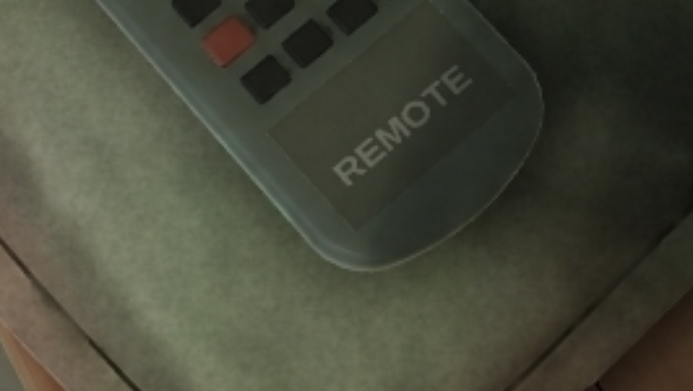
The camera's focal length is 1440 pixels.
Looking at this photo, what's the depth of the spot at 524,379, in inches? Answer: 9.6 in
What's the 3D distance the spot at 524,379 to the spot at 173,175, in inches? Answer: 2.7 in
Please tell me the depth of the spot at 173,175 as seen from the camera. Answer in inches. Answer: 9.6 in
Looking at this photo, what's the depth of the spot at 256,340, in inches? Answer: 9.5 in
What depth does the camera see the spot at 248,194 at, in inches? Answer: 9.7 in
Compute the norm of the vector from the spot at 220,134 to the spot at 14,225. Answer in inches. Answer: 1.7 in
